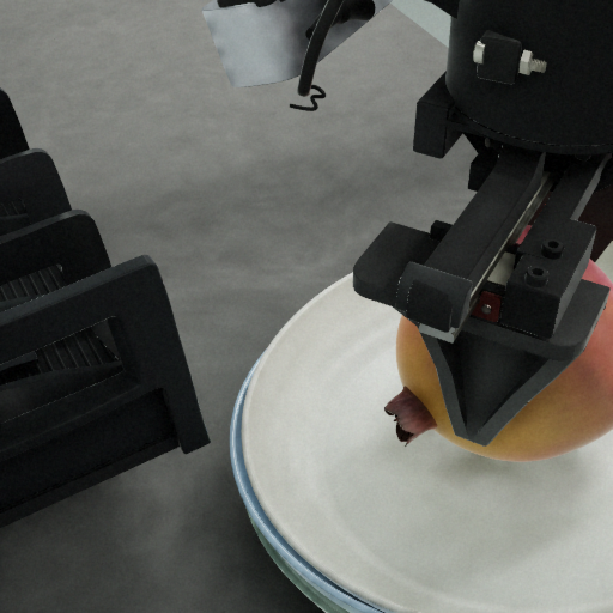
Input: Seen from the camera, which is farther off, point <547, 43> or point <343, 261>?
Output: Point <343, 261>.
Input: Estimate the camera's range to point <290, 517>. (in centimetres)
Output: 33.4 cm.
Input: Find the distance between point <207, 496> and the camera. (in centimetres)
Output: 38.4 cm.
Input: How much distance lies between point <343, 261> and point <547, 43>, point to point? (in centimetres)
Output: 27.4 cm.
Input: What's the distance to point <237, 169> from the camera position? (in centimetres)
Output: 58.7 cm.
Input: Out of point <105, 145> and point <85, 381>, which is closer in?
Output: Point <85, 381>.
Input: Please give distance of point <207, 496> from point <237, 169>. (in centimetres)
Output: 25.5 cm.
